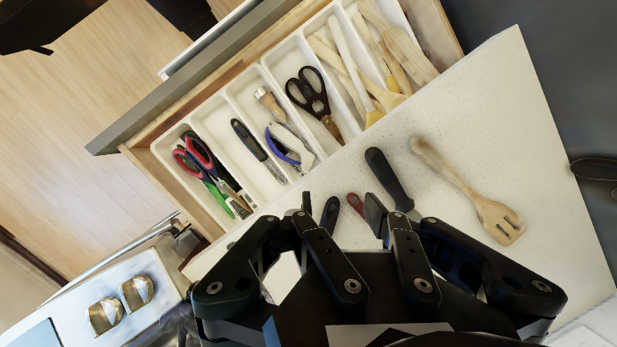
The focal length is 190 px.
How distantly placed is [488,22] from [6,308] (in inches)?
87.19

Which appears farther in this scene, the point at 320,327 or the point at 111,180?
the point at 111,180

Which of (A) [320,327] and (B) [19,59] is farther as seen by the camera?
(B) [19,59]

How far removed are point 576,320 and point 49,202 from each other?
2.259 meters

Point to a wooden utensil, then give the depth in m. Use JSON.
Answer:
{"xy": [405, 86], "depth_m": 0.429}

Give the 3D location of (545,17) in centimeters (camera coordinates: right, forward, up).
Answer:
(32.8, 26.5, 21.6)

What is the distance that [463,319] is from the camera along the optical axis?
0.208 ft

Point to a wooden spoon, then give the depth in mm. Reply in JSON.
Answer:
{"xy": [393, 100], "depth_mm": 403}

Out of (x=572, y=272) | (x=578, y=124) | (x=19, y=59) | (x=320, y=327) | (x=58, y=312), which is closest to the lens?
(x=320, y=327)

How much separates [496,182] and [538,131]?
0.108 meters

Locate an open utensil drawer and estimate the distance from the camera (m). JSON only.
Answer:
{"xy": [259, 22], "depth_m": 0.308}

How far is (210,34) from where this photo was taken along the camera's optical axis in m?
0.330

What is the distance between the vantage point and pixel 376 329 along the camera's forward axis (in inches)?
2.33

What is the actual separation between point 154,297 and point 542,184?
2.335 ft

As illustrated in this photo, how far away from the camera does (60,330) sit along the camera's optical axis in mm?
334

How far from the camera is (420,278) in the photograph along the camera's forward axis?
0.232 ft

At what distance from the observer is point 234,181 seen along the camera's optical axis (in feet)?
1.472

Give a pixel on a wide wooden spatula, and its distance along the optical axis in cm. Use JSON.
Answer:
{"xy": [393, 38], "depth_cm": 39.8}

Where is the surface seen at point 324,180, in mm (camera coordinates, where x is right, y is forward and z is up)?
(26, 320, -11)

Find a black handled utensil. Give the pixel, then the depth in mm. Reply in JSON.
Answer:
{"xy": [379, 161], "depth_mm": 301}

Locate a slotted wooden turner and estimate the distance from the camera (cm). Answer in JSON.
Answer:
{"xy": [488, 216], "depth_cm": 34.9}

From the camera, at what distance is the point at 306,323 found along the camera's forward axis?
0.061 meters

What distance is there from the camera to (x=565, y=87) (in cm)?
29.3
